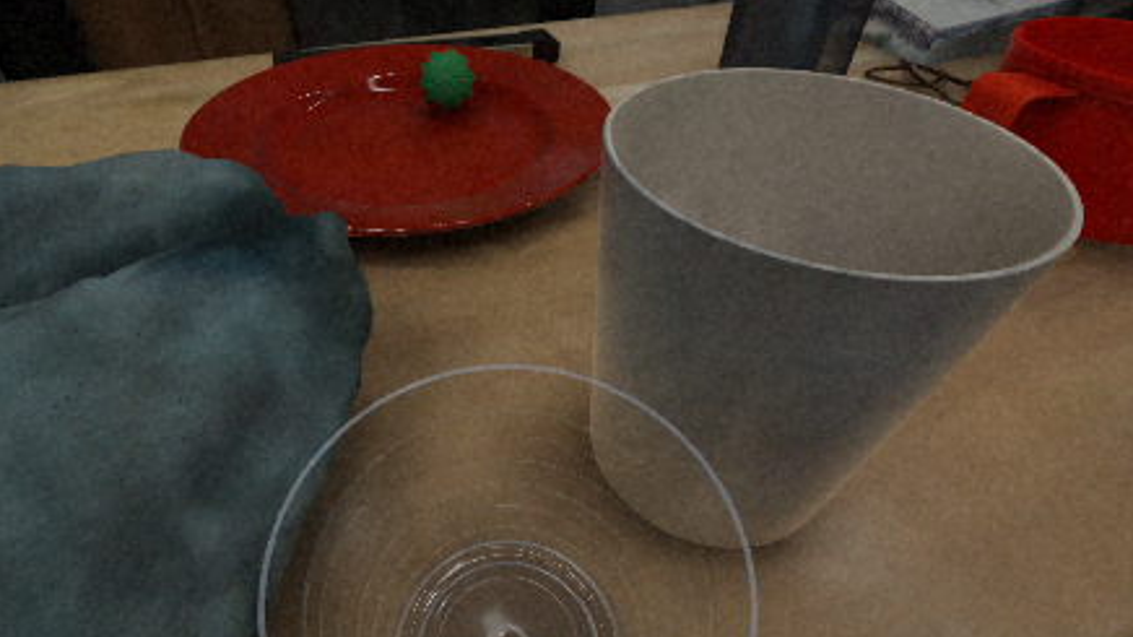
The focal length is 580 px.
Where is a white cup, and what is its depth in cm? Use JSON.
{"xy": [840, 217], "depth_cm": 18.1}
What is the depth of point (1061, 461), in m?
0.211
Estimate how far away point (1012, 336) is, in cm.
25.8
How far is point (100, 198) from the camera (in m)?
0.164
